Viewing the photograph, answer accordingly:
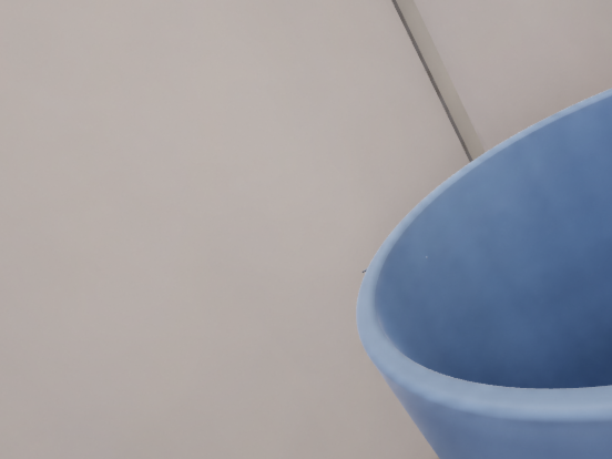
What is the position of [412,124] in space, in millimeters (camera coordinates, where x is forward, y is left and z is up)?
(169, -35, 34)

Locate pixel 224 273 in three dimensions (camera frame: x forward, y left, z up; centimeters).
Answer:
(16.6, 2.3, -1.3)

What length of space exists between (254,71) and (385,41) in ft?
0.136

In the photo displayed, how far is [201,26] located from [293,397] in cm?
11.5

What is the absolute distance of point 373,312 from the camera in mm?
68

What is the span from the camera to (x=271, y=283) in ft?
0.554

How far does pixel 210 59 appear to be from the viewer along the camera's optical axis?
0.508ft

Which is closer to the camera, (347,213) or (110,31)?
(110,31)

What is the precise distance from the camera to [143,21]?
0.494ft

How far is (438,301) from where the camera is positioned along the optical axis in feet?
0.295

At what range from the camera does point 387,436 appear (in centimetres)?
18.5

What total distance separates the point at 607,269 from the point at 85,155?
13.3 cm

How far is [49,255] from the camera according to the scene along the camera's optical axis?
0.156m

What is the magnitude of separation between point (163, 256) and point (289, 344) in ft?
0.154

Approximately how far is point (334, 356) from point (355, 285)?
24 millimetres

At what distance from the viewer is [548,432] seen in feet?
0.124

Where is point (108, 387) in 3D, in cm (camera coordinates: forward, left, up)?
(16.5, 5.5, -4.5)

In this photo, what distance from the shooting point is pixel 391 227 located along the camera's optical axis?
173 mm
